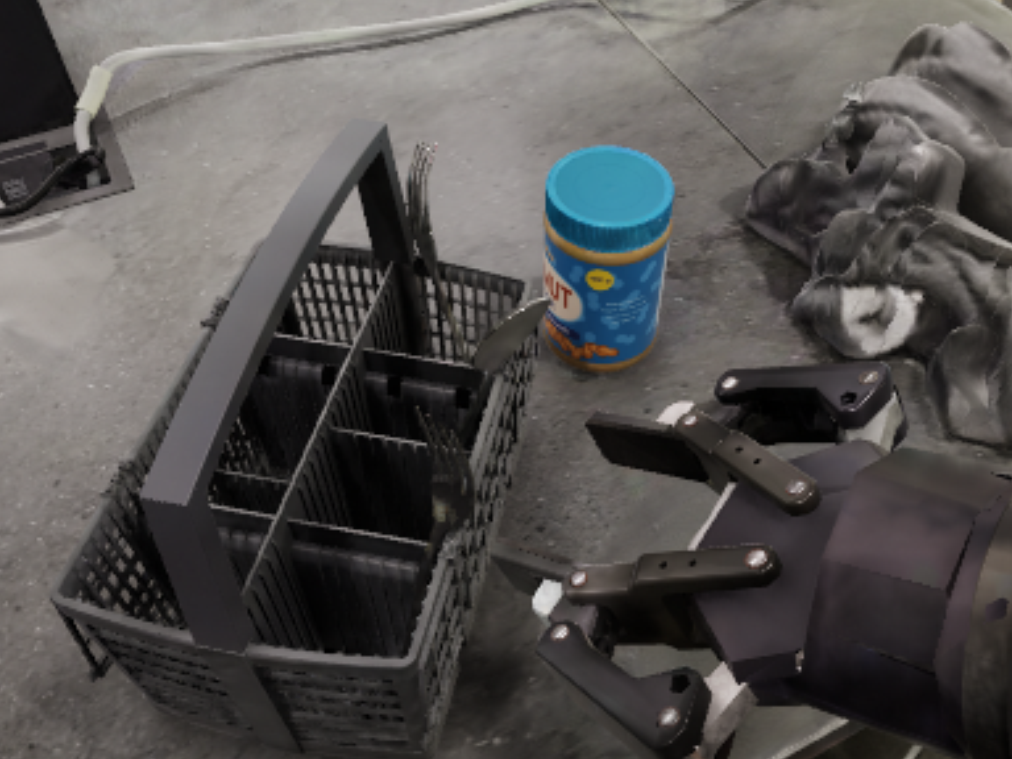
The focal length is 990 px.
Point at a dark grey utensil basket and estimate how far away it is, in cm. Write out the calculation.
Pixel: (351, 438)
Edge pixels: (224, 732), (397, 176)
Apparent span = sqrt((397 - 224)**2 + (732 - 176)**2) = 582 px
Actual span ~ 27.2 cm
Depth = focal length * actual span / apparent span = 990 * 27.2 / 582 = 46.3 cm
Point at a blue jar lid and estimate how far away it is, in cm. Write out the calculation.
Pixel: (596, 196)
Edge pixels: (546, 198), (672, 198)
Apparent span = 672 - 546 = 126 px
Actual span ~ 7.0 cm
Depth = focal length * actual span / apparent span = 990 * 7.0 / 126 = 55.0 cm
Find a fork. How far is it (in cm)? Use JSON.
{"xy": [451, 499], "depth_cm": 40.8}
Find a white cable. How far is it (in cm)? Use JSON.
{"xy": [98, 72], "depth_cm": 76.3}
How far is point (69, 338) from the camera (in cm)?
63.1
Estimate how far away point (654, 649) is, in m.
0.514
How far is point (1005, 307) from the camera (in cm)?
61.6
